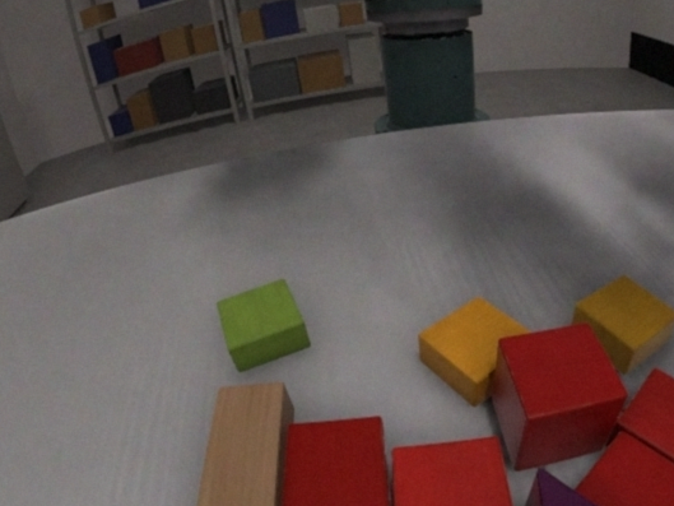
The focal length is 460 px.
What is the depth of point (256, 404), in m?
0.133
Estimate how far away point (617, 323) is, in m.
0.144
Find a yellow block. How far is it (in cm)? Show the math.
Position in the image: (459, 337)
Opposite edges: (443, 381), (494, 306)
Apparent span = sqrt((494 - 443)^2 + (381 - 306)^2) = 91 px
True span: about 3.2 cm
Depth = focal length * true span / apparent span = 460 * 3.2 / 91 = 16.2 cm
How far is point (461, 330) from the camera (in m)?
0.151
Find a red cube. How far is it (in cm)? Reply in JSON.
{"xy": [547, 400], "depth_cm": 10.7}
